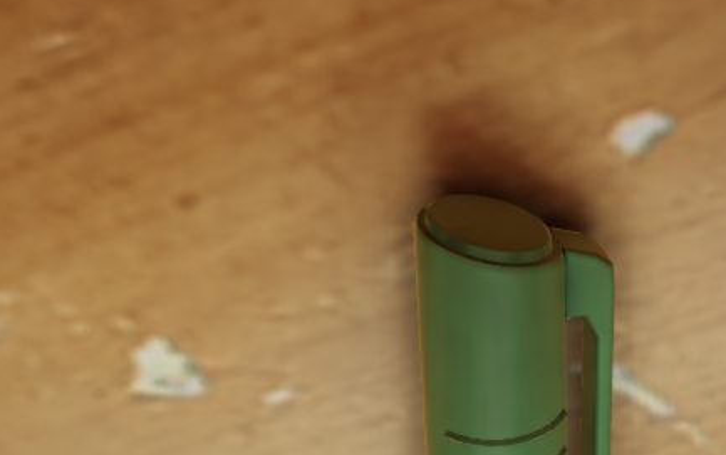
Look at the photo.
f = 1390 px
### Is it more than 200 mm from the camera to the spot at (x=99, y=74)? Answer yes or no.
no

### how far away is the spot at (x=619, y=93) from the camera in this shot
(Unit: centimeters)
Somewhere near 11.6 cm.

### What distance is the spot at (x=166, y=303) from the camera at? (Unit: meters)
The depth is 0.130 m.

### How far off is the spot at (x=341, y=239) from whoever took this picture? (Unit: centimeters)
About 12.5 cm.

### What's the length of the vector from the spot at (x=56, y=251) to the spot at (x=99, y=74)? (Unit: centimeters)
Somewhere around 1.8 cm.

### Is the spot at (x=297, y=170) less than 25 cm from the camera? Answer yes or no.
yes

